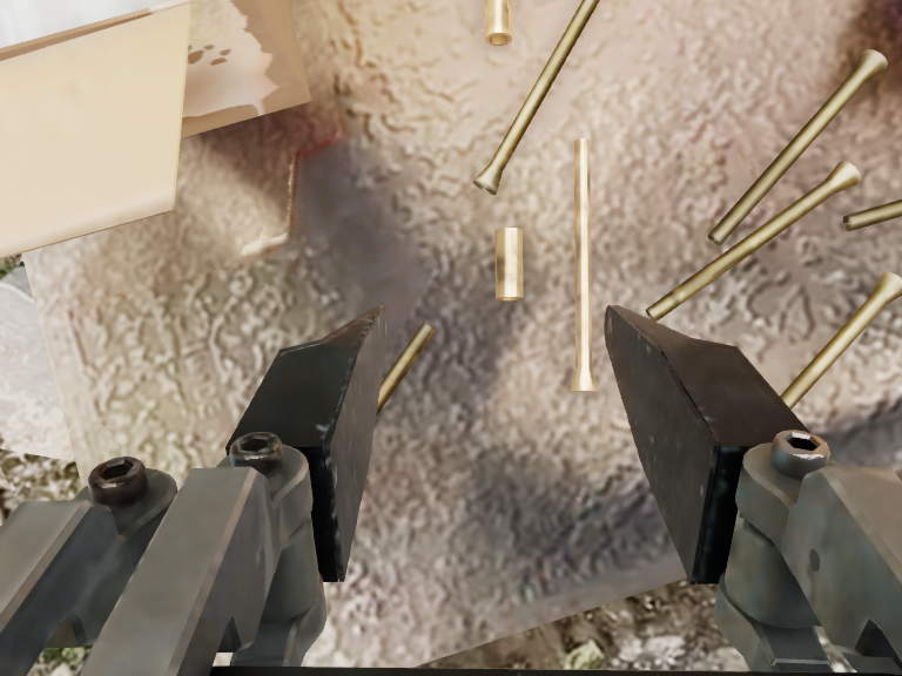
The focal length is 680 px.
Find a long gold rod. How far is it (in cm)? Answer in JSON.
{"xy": [581, 221], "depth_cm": 20.3}
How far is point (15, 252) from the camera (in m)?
0.142
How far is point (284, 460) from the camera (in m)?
0.073
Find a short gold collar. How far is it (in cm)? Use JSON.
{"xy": [506, 247], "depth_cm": 20.2}
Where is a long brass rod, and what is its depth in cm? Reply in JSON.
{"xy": [724, 262], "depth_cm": 19.8}
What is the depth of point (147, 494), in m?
0.068
